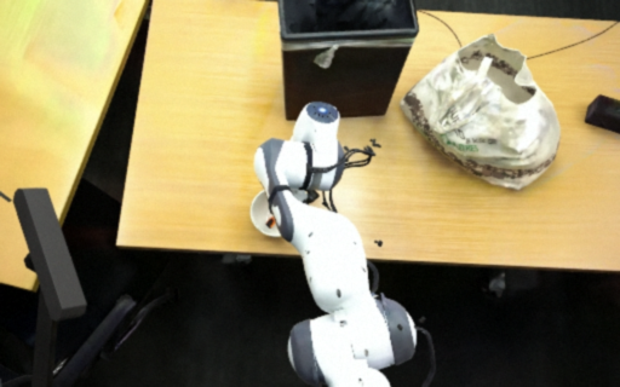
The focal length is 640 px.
Prompt: Work out how far the dark trash bin @ (363, 93) is from the spot at pixel (271, 142).
Response: About 0.4 m.

Prompt: How much more remote from the camera is the spot at pixel (472, 21) than the white cloth bag @ (494, 144)?
Response: 0.3 m more distance.

Prompt: Q: distance between the white cloth bag @ (494, 144) and the spot at pixel (299, 39)?
Response: I get 0.5 m.

Prompt: Next: the dark trash bin @ (363, 93) or the spot at pixel (271, 142), which is closer to the camera?
Response: The spot at pixel (271, 142) is closer to the camera.

Prompt: Identify whichever of the spot at pixel (297, 321) and the spot at pixel (299, 39) lies farther from the camera.
Response: That's the spot at pixel (297, 321).

Prompt: Given the spot at pixel (187, 315) and the spot at pixel (267, 108), return the one farther from the camera.
Response: I think the spot at pixel (187, 315).

Prompt: Roughly how far is the spot at pixel (187, 315) from the spot at pixel (276, 346) in the actual scene?
Response: I get 0.3 m.

Prompt: Is the spot at pixel (276, 346) nearer than 1 m to the camera or not? Write 1 for yes and 0 for no.
Response: 0

